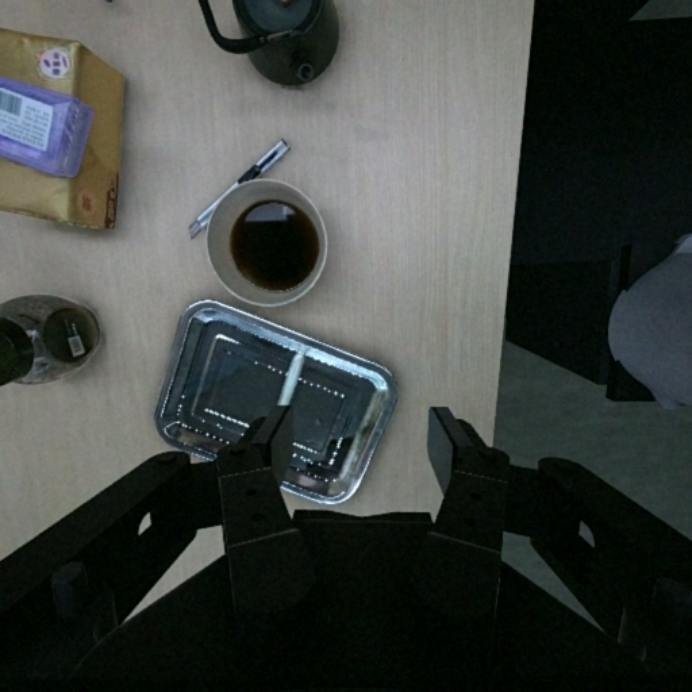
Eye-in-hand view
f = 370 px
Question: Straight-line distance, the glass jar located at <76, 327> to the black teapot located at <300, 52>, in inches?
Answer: approx 14.4in

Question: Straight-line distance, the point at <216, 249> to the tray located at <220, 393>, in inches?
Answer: approx 6.9in

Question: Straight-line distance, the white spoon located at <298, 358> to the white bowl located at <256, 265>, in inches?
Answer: approx 4.5in

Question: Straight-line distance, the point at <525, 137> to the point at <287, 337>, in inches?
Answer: approx 30.6in

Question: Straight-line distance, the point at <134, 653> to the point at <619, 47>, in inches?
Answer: approx 46.3in

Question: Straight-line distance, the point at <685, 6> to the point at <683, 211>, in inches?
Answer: approx 22.2in

